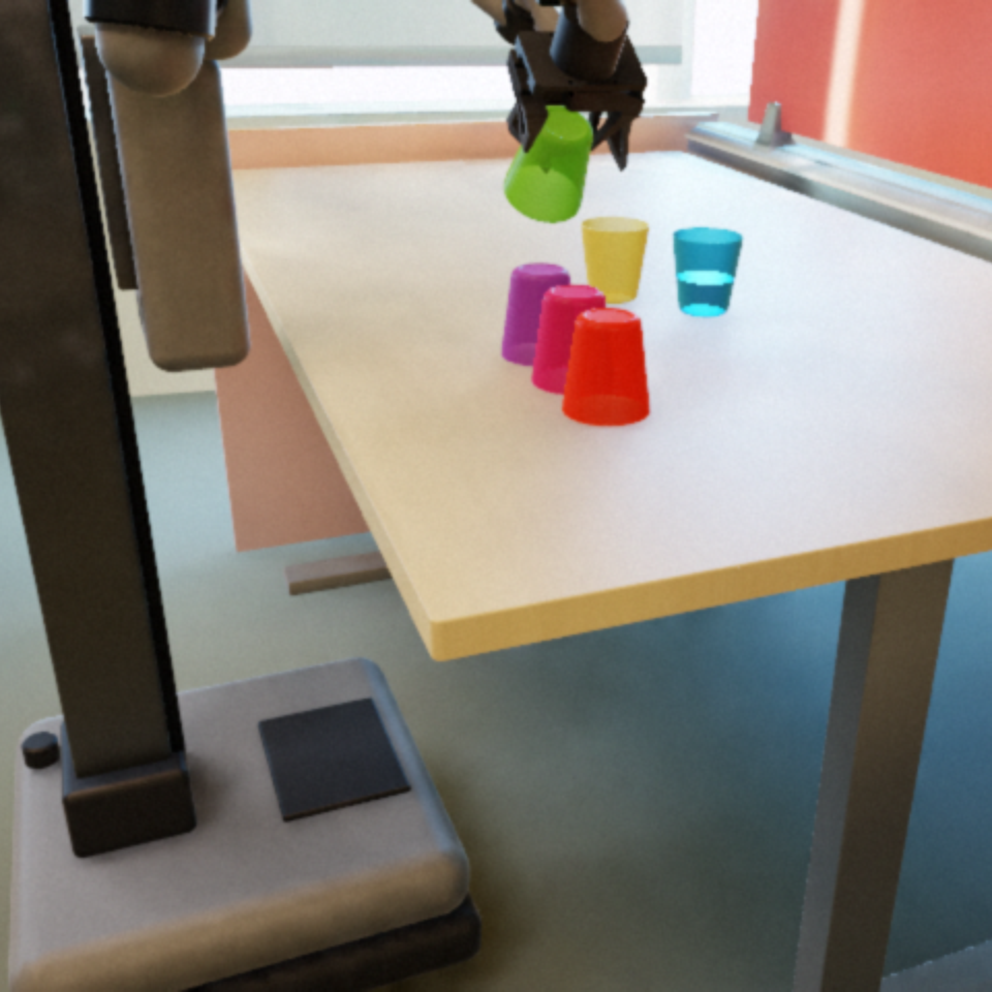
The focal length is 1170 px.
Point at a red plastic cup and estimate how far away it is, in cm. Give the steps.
Position in the image: (596, 389)
Opposite edges: (606, 308), (606, 425)
Apparent size = 425 - 308 = 117 px
True size ≈ 10.0 cm
Distance from the camera = focal length × true size / apparent size = 1170 × 10.0 / 117 = 100.0 cm
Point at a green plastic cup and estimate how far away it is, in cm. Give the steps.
Position in the image: (552, 170)
Opposite edges: (516, 152), (586, 175)
Apparent size = √((586 - 516)² + (175 - 152)²) = 74 px
True size ≈ 6.7 cm
Distance from the camera = focal length × true size / apparent size = 1170 × 6.7 / 74 = 105.9 cm
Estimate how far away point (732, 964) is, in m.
1.413
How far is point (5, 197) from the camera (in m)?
1.014
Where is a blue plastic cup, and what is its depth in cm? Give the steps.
Position in the image: (718, 263)
Opposite edges: (676, 272), (735, 272)
Apparent size = 735 - 676 = 59 px
True size ≈ 6.4 cm
Distance from the camera = focal length × true size / apparent size = 1170 × 6.4 / 59 = 126.9 cm
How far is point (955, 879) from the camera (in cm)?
155.2
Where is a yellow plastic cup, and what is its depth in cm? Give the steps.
Position in the image: (623, 251)
Opposite edges: (585, 260), (642, 260)
Apparent size = 642 - 585 = 57 px
True size ≈ 6.4 cm
Distance from the camera = focal length × true size / apparent size = 1170 × 6.4 / 57 = 131.4 cm
